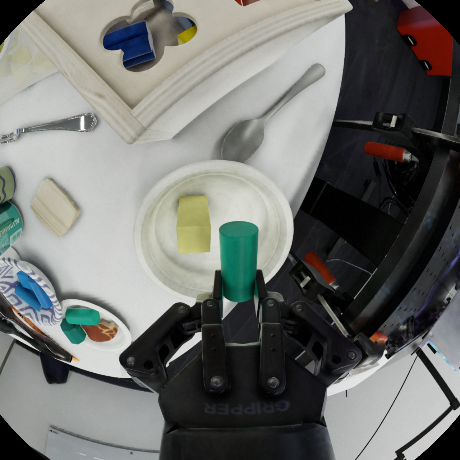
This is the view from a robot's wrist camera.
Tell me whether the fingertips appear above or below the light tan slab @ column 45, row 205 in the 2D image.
below
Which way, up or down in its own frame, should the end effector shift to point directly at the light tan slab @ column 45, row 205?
up
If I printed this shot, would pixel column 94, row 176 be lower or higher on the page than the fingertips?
higher
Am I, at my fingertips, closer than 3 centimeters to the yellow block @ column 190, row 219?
no
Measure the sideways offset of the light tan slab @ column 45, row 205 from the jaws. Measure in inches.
left: 9.5 inches
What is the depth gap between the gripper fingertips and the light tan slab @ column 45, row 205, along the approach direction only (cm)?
4.0 centimeters
